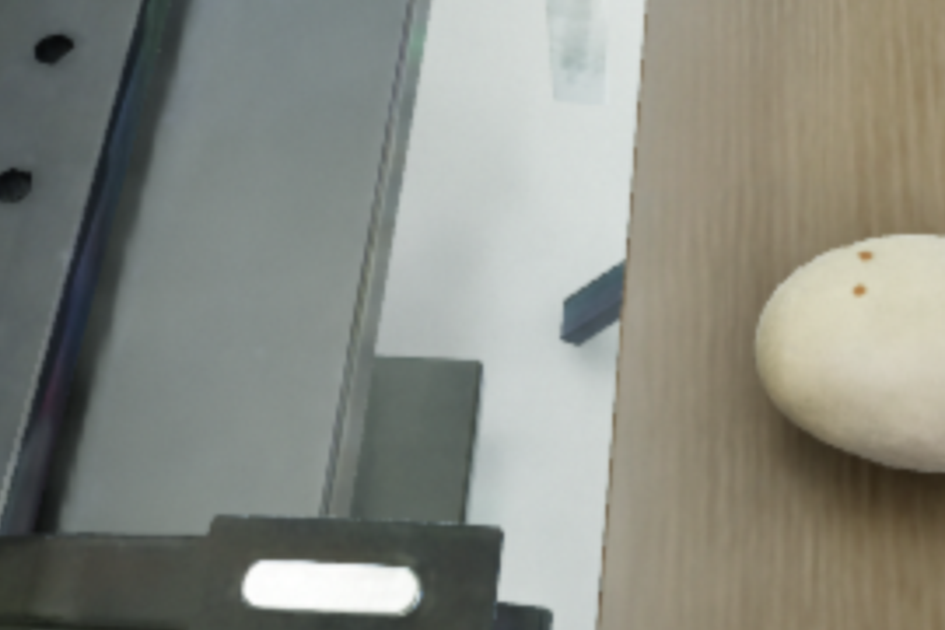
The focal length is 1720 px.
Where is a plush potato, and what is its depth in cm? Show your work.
Pixel: (869, 348)
Endpoints: (925, 235), (925, 472)
Size in the image = 472 − 235 = 237 px
True size ≈ 4.1 cm
Distance from the camera = focal length × true size / size in the image = 1720 × 4.1 / 237 = 29.8 cm
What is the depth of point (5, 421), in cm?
22.7
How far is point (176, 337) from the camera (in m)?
0.250
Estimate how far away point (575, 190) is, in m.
1.189
